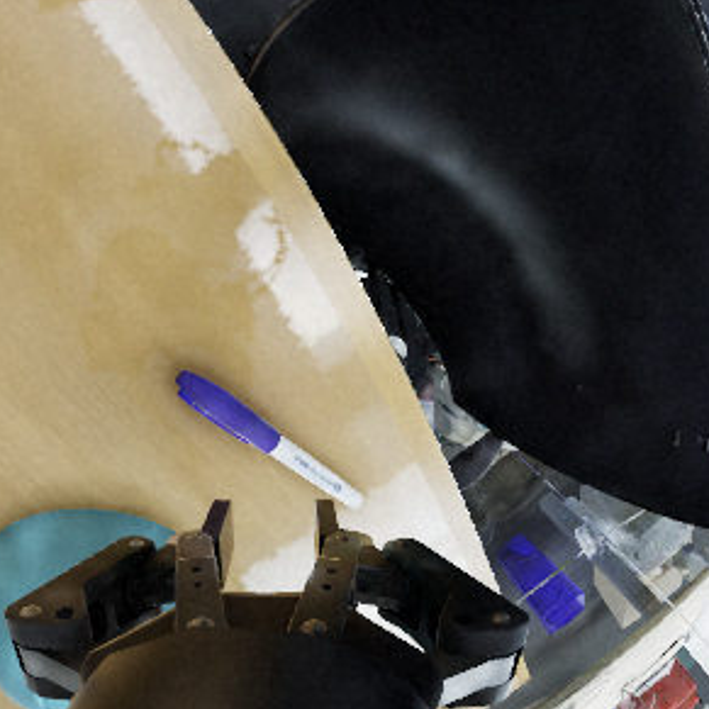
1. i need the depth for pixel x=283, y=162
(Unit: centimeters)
21.1
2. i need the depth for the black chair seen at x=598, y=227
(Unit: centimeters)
24.7
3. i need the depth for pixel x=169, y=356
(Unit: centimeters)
22.1
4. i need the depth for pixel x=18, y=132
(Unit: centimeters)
15.8
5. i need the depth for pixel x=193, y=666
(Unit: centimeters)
5.5
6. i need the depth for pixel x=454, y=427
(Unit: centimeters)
117.9
